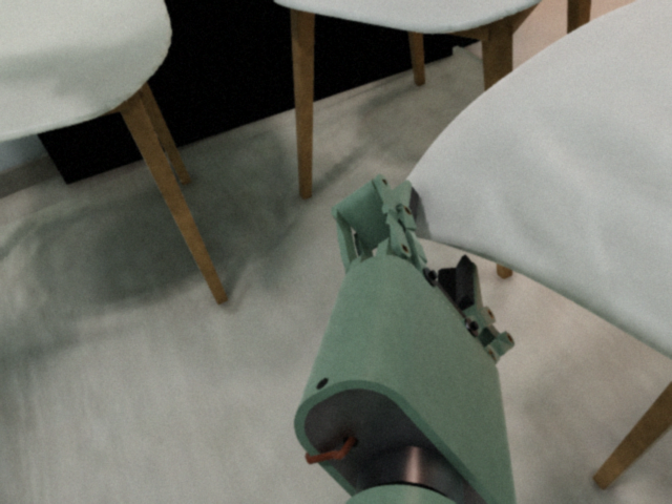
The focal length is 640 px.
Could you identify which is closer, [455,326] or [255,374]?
[455,326]

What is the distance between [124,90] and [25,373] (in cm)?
49.7

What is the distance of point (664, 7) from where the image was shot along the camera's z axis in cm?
32.9

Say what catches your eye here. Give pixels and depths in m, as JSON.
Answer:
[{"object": "chair", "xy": [635, 449], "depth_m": 0.633}]

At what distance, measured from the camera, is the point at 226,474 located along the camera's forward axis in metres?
0.799

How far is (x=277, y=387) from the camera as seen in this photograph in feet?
2.868

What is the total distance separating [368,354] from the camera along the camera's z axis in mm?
220

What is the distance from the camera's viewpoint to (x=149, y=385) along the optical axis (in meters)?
0.908

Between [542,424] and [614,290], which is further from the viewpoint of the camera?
[542,424]

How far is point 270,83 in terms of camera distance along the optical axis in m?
1.278

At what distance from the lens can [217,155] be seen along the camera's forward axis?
1.261m

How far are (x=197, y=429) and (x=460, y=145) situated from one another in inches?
24.43

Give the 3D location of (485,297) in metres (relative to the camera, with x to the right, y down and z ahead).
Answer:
(0.217, 0.066, 0.926)

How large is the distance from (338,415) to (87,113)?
581 mm

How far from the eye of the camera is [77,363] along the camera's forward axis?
3.134ft

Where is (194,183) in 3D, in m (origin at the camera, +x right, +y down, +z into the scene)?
(-0.268, -0.131, 1.212)

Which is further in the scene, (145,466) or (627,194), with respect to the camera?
(145,466)

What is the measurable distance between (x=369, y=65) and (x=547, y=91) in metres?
1.058
